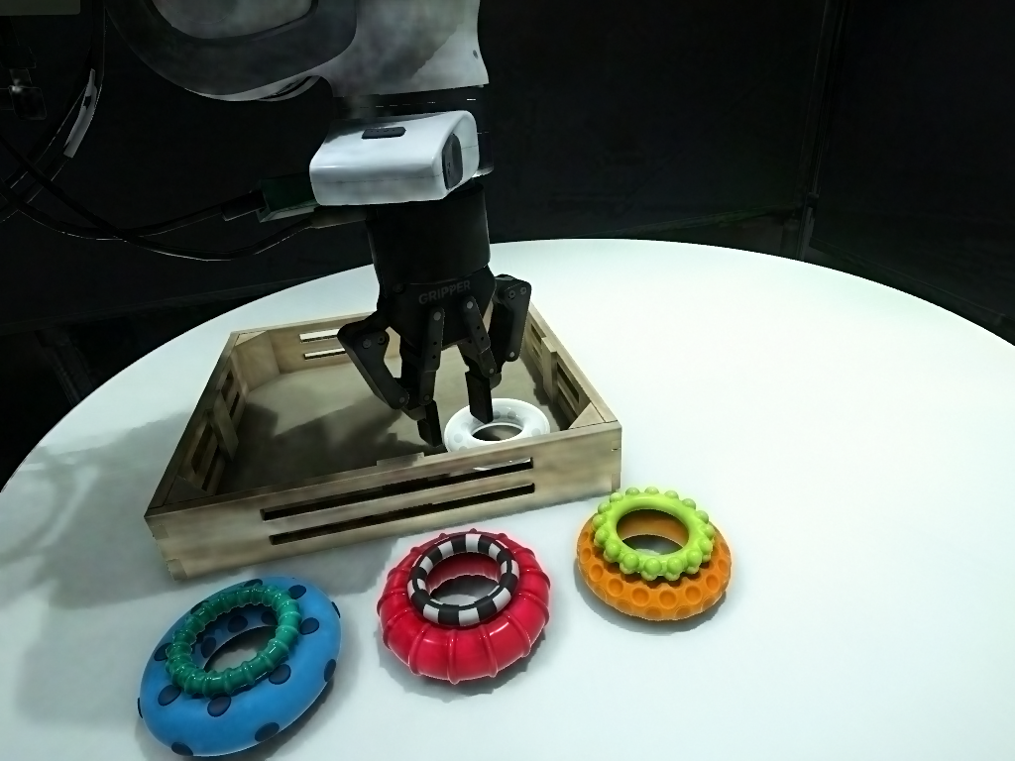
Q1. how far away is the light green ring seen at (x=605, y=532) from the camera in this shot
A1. I'd say 13.3 inches.

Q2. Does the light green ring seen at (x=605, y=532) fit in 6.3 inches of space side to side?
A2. Yes

